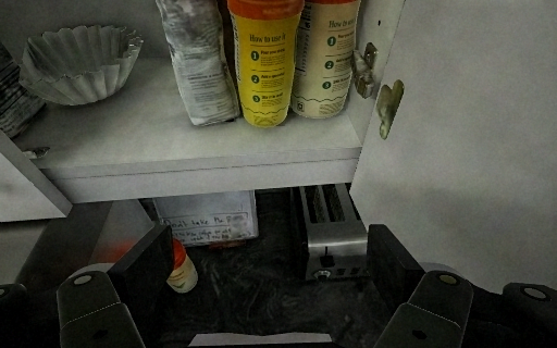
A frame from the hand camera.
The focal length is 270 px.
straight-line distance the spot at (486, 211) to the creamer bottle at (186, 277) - 26.5 inches.
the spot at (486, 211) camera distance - 6.3 inches.
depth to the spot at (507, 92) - 5.4 inches.
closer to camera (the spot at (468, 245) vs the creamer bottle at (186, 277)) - The spot at (468, 245).
